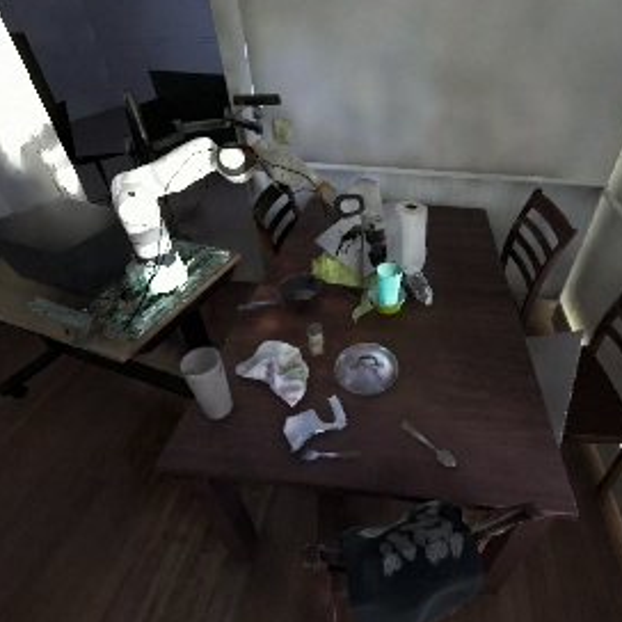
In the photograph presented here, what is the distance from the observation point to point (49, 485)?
190.5 centimetres

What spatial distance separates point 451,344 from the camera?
1166 millimetres

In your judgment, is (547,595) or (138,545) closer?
(547,595)

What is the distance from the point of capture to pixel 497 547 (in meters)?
1.08

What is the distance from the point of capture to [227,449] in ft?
3.39

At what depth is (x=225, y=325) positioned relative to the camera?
2486mm

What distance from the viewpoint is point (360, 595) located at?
61.0cm

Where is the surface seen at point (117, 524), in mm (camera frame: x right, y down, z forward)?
(-680, 780, 1738)

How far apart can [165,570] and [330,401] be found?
0.99m

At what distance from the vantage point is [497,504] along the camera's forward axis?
827 mm

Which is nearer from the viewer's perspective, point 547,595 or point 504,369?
point 504,369

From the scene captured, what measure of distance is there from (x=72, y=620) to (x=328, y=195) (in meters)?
1.66

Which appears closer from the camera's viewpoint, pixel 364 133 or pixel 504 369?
pixel 504 369

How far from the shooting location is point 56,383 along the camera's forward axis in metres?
2.32

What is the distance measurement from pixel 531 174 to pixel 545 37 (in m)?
0.61

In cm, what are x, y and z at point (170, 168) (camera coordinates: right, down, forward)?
(-39.8, -46.9, 118.8)

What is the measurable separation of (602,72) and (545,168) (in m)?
0.46
